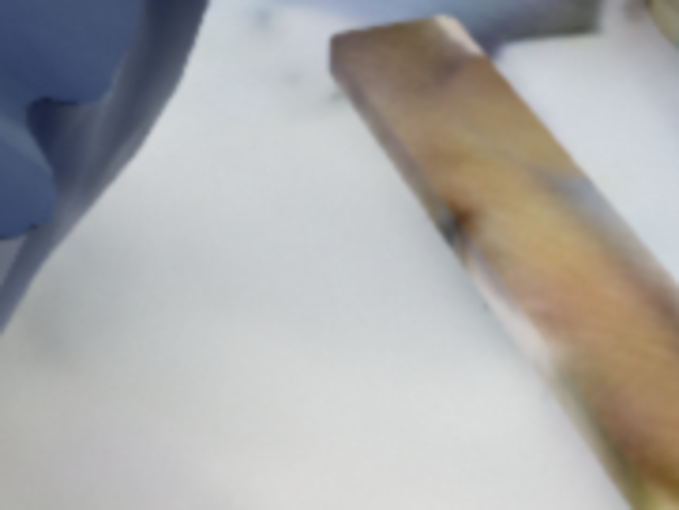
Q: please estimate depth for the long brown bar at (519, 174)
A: 31.2 cm
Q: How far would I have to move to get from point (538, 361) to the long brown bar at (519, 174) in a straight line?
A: 4.6 cm
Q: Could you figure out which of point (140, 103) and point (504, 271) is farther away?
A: Point (504, 271)
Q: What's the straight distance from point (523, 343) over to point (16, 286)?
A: 10.3 cm
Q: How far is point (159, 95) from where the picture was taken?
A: 22.0 cm
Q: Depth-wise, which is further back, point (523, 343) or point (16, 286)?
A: Point (523, 343)
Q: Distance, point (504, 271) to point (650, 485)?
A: 5.3 cm
